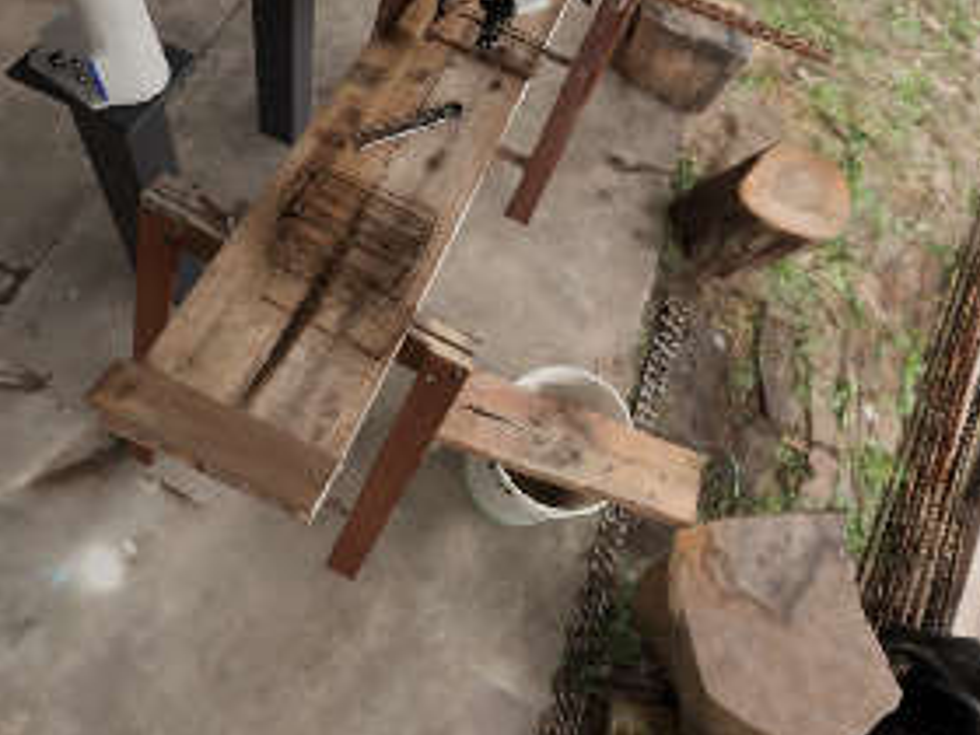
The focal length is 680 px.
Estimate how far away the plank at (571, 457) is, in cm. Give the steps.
Real size ≈ 15.8 cm
Opposite edges: (561, 486), (588, 413)
Size in the image = sqrt((588 - 561)^2 + (486 - 413)^2) = 78 px
Distance = focal length * real size / size in the image = 680 * 15.8 / 78 = 137.7 cm
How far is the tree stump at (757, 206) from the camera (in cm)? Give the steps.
Real size ≈ 29.9 cm
Opposite edges: (736, 165), (783, 258)
Size in the image = sqrt((783 - 736)^2 + (258 - 165)^2) = 104 px
Distance = focal length * real size / size in the image = 680 * 29.9 / 104 = 195.5 cm
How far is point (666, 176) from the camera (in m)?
2.281
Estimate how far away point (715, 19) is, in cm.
220.3
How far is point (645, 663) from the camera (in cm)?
158.8
